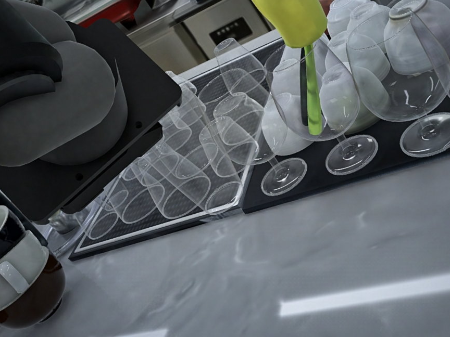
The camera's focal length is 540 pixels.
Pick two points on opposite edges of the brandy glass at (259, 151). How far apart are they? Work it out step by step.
True size ≈ 15.0 cm
Edges: (220, 74), (281, 194)
Size in the image = √((281 − 220)² + (194 − 74)²) = 135 px
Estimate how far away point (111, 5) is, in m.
2.557
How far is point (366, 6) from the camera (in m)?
0.742
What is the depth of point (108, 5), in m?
2.563
